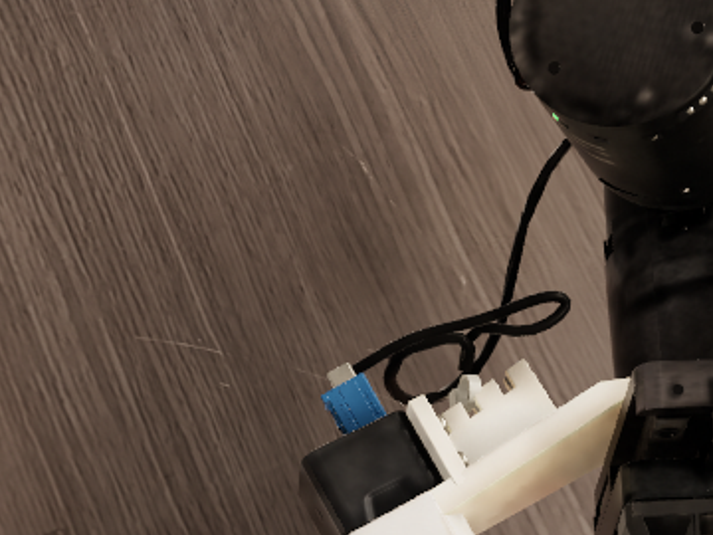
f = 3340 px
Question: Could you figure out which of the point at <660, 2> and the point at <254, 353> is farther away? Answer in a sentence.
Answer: The more distant is the point at <254, 353>.

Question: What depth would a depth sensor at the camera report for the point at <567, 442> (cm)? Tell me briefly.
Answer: Looks like 87.8 cm.

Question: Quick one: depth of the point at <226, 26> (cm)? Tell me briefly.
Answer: 117.3 cm or so.

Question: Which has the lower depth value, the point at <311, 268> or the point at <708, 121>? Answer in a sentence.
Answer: That's the point at <708, 121>.

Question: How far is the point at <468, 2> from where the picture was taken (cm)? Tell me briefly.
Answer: About 118.8 cm from the camera.

